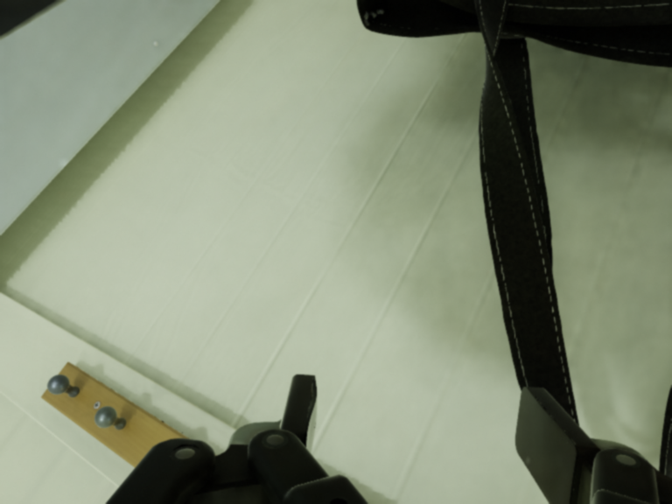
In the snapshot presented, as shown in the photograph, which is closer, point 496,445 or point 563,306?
point 496,445

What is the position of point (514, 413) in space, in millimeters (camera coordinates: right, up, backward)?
(138, -125, -393)

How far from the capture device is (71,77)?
713 mm

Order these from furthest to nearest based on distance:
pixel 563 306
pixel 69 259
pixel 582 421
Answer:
1. pixel 69 259
2. pixel 563 306
3. pixel 582 421

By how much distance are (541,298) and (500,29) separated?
0.21 m

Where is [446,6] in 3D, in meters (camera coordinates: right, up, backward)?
(0.103, 0.228, -0.474)

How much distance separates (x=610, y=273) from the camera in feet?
1.41

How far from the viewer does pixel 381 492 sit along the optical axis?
394 millimetres

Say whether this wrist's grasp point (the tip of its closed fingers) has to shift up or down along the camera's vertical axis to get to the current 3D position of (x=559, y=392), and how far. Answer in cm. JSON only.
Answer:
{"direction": "down", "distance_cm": 2.9}

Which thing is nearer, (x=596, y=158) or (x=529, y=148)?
(x=529, y=148)

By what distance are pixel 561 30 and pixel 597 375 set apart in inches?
10.91

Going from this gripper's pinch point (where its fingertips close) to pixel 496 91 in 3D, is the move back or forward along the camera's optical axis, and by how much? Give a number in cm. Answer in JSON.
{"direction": "forward", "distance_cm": 17.0}

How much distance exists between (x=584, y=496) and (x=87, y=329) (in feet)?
2.00

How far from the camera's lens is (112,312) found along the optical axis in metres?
0.61

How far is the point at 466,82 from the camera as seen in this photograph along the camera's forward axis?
0.63 m

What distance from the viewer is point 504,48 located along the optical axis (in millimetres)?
436

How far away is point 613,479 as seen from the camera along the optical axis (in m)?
0.11

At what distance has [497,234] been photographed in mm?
316

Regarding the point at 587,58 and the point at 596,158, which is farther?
the point at 587,58

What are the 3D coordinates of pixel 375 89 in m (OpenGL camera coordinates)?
(0.054, 0.219, -0.686)

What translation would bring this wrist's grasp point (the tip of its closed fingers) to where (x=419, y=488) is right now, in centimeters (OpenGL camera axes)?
(3.8, -13.1, -21.9)

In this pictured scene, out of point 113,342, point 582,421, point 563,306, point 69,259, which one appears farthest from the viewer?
point 69,259

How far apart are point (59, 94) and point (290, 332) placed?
0.49 metres

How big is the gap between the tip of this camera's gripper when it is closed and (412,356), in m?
0.29

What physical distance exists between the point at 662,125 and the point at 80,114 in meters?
0.73

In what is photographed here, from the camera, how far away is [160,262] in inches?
25.00

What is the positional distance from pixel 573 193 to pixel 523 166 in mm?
201
